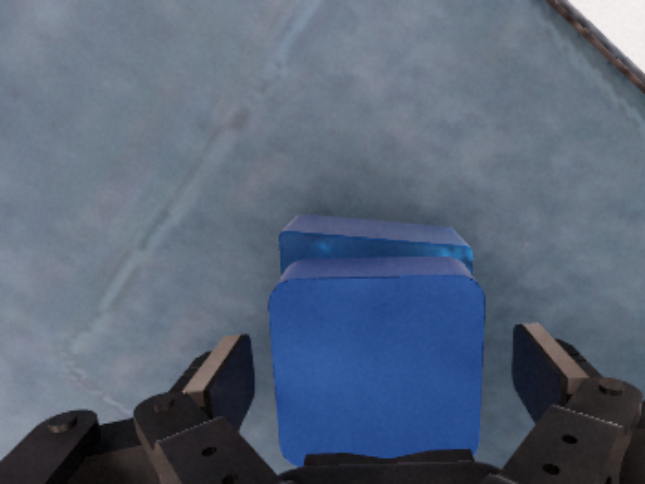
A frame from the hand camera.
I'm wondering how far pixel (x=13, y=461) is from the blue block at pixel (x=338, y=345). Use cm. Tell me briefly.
Measured point to point, the blue block at pixel (x=338, y=345) and pixel (x=13, y=461) are 7.6 centimetres apart.

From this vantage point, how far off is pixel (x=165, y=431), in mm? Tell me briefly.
Measured from the camera, pixel (x=165, y=431) is 95 millimetres away.

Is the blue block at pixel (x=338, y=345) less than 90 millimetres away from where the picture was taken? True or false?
false

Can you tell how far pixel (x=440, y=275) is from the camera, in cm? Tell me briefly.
From where the picture was taken, pixel (x=440, y=275) is about 12.8 centimetres away.

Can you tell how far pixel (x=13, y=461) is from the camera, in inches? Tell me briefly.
The z-distance from the camera to pixel (x=13, y=461) is 3.6 inches.

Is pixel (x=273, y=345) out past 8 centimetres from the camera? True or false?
true

